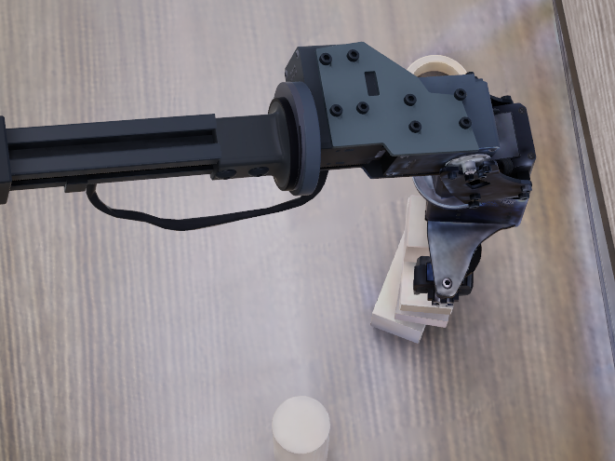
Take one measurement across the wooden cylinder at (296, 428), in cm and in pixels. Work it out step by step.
Real size ≈ 2.9 cm
Endpoints: (271, 428), (330, 428)
Apparent size = 330 - 271 = 59 px
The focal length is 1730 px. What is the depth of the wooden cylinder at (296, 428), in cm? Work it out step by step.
Distance = focal length · real size / apparent size = 1730 · 2.9 / 59 = 85.0 cm
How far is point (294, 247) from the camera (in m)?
1.00
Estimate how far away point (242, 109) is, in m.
1.03
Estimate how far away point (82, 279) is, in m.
0.99
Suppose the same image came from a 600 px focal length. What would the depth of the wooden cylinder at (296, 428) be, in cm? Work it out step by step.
Distance = focal length · real size / apparent size = 600 · 2.9 / 59 = 29.5 cm
